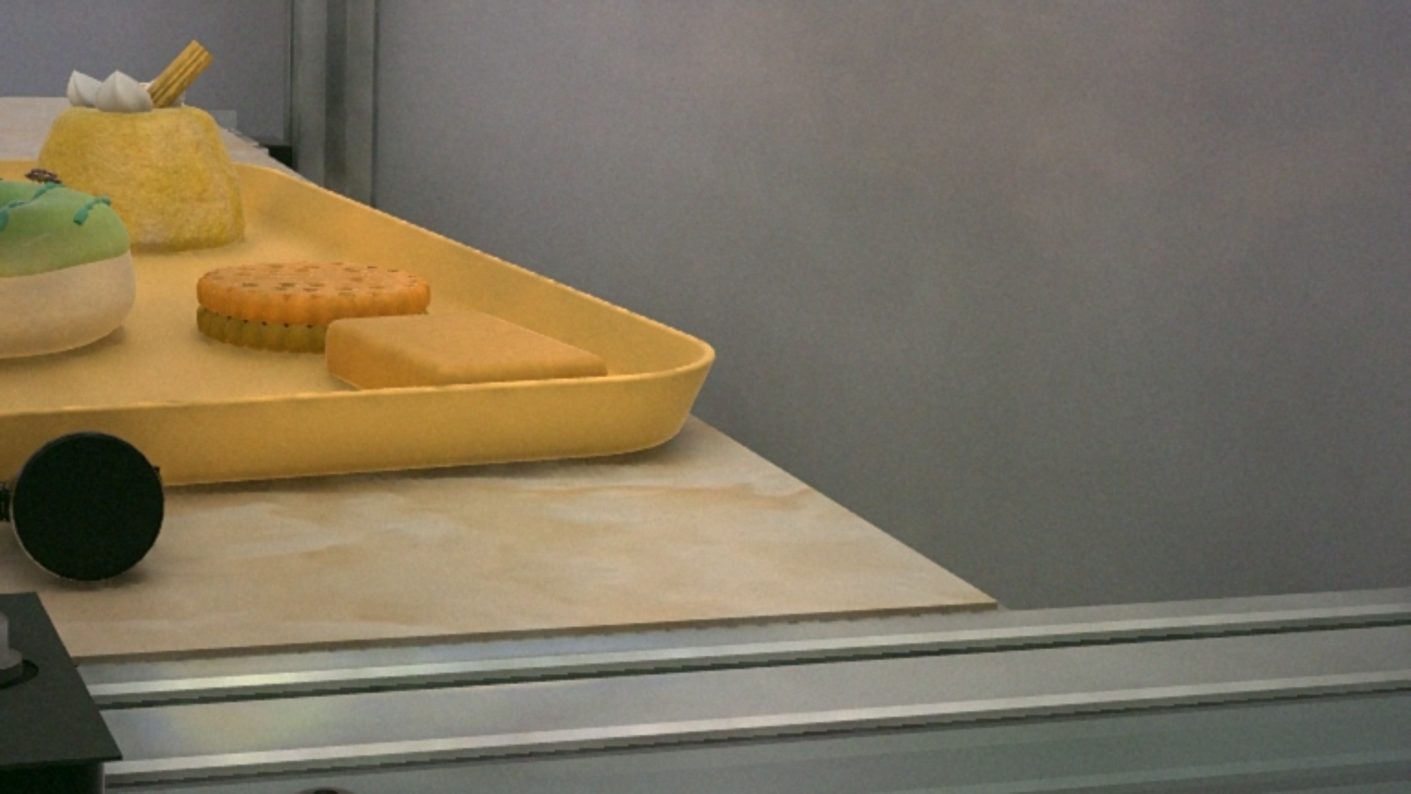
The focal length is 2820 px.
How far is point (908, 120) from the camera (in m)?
0.627
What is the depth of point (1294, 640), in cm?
40.5
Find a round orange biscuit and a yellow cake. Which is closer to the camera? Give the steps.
Round orange biscuit: at (294, 304), depth: about 56.4 cm
Yellow cake: at (162, 136), depth: about 68.7 cm
Depths: 56.4 < 68.7
Closer to the camera: round orange biscuit
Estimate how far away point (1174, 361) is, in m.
0.518
